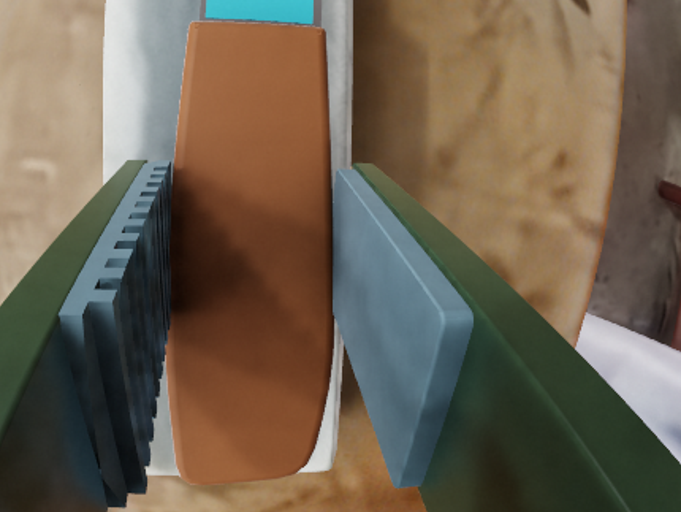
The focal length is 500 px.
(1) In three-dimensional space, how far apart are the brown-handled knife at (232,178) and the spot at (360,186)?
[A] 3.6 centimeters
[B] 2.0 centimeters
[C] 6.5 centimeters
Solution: B
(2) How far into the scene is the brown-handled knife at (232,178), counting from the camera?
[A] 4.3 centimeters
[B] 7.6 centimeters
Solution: B
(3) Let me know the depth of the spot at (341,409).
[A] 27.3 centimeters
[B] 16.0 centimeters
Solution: B
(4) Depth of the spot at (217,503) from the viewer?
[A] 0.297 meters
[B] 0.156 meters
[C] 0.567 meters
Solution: B
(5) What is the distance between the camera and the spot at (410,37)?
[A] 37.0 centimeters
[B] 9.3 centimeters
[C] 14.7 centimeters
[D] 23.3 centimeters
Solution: C
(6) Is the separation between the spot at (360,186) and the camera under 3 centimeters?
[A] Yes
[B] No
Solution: B
